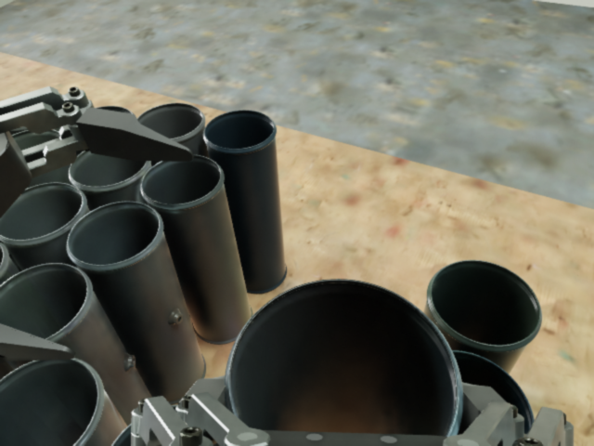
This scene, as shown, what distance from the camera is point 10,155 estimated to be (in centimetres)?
22.1

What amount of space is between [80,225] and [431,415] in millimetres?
378

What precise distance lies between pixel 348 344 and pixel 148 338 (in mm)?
324

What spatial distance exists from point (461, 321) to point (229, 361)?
0.351 m

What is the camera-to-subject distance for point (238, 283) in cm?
61.3

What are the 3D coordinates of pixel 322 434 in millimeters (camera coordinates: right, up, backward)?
(7, -58, -131)

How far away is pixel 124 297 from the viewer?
0.448m

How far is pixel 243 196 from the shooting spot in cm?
59.1

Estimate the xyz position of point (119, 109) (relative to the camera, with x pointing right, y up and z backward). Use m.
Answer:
(-0.235, 0.150, -0.626)

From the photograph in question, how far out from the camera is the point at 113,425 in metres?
0.353

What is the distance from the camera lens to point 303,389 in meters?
0.271

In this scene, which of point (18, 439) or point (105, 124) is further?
point (18, 439)

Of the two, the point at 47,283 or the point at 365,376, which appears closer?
the point at 365,376

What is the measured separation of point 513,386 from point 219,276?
1.132 feet

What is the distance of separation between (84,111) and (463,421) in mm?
219

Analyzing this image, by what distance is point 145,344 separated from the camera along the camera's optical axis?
19.93 inches

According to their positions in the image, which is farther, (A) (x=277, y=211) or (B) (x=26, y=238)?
(A) (x=277, y=211)

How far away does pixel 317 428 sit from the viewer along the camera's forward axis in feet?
1.036

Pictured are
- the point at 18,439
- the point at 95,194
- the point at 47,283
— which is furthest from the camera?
the point at 95,194

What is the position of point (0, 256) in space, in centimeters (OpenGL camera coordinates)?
(-29.2, -3.3, -46.7)

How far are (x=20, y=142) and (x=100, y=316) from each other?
0.950 feet

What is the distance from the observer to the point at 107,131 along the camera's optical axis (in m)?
0.231

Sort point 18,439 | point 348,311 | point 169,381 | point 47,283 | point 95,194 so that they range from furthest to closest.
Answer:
point 169,381
point 95,194
point 47,283
point 18,439
point 348,311
